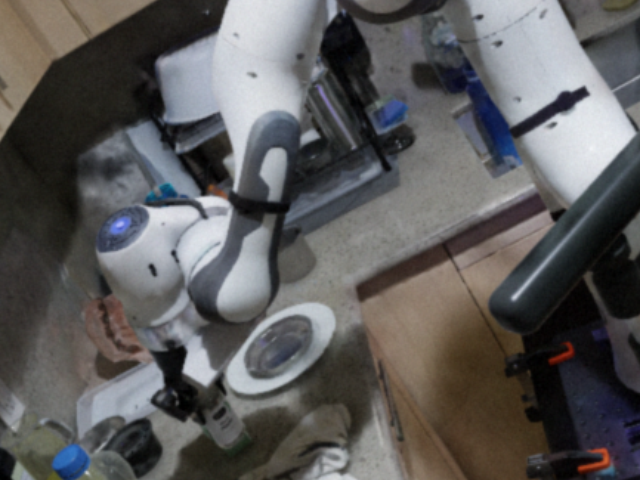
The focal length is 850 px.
please estimate depth for the white cloth towel at (324, 451)

Around 1.21 meters

Could you tell me how far apart the drying mat at (334, 207) and the small spice jar at (223, 426) really are?

Around 0.79 meters

how far away is the drying mat at (334, 207) from the camera in this shot

Around 1.90 meters

Depth of the surface at (445, 222) from the viewer?

Around 1.62 meters

Checking: how far is the small spice jar at (223, 426) from my camera right now?

Around 1.20 meters

Does the camera see the surface at (250, 67) at a greater distance than the surface at (373, 297)? (yes/no)

No

I want to know how far the surface at (93, 115) is from the camera.

Around 2.06 meters

Which of the surface at (467, 108) and the surface at (129, 333) is at the greater distance from the camera?

The surface at (467, 108)

